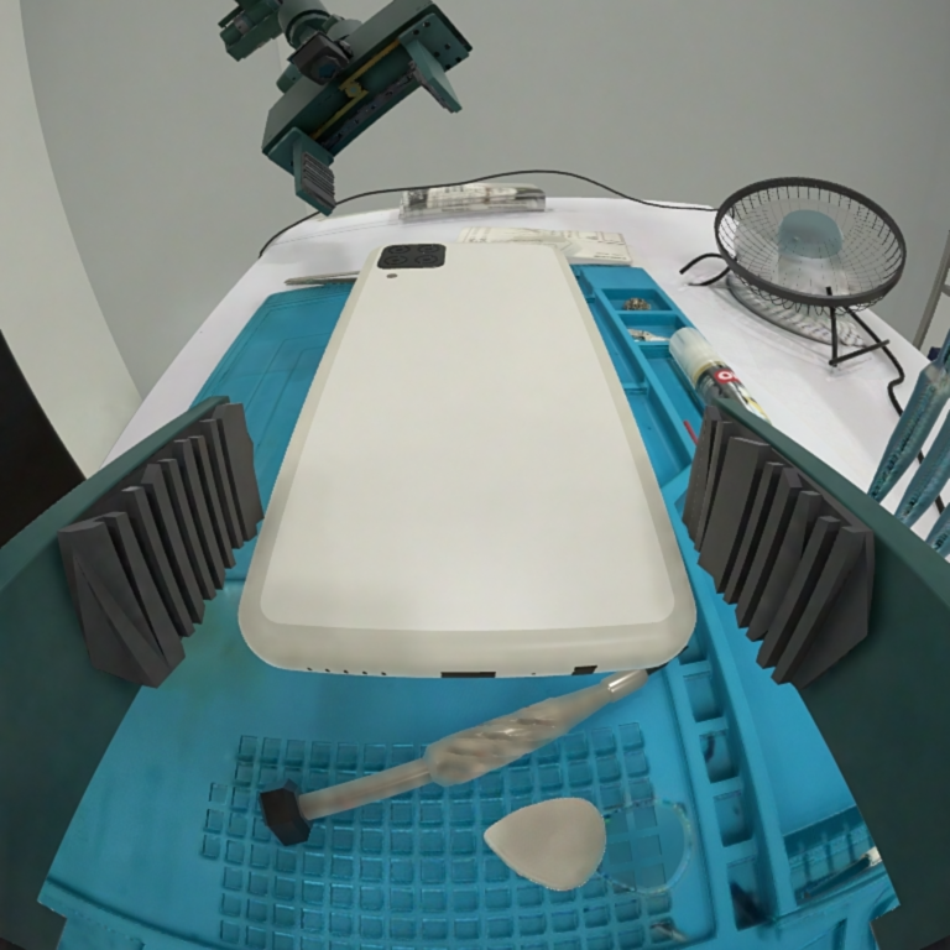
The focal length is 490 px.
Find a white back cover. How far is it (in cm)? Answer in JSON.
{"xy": [497, 485], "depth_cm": 9.0}
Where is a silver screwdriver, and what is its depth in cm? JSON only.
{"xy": [492, 746], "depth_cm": 10.9}
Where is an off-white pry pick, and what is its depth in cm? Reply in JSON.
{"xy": [563, 854], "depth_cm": 9.5}
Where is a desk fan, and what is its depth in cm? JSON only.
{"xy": [836, 249], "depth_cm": 25.0}
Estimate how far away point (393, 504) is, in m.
0.09
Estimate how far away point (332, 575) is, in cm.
7.6
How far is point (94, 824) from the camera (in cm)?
9.3
